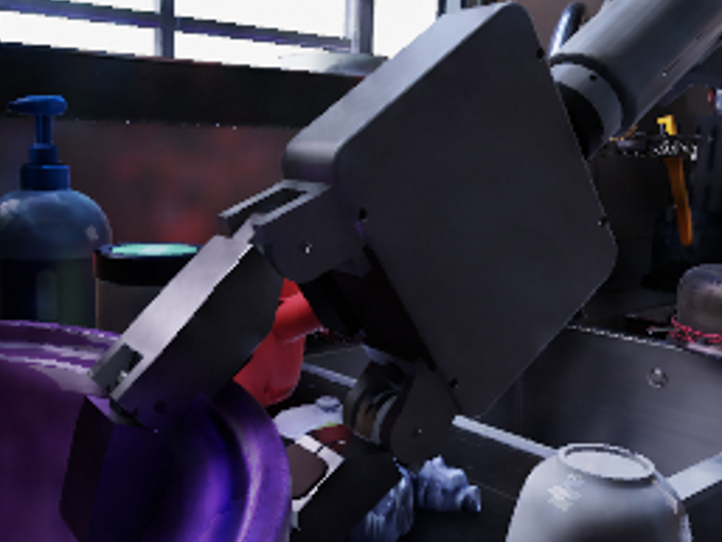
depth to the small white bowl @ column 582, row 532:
408 mm.
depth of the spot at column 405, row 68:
331 mm.
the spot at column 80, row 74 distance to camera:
711 mm.
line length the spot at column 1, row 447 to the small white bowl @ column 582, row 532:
290 mm.
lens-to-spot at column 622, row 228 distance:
1397 mm.
